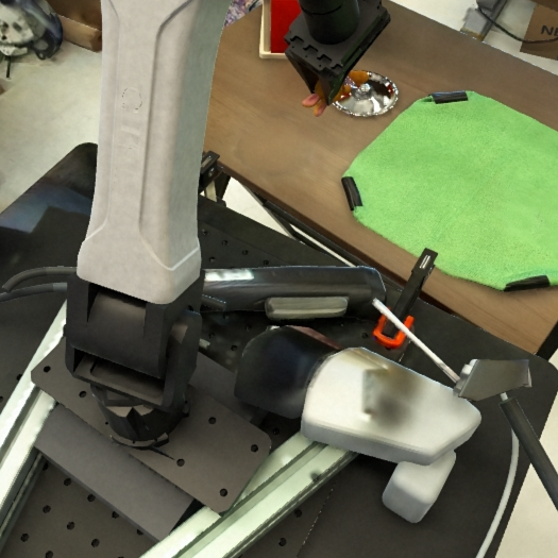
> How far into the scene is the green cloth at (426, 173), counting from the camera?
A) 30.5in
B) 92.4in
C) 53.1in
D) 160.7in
A
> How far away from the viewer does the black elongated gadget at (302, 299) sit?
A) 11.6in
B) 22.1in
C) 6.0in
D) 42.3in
B
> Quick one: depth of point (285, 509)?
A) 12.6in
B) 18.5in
B
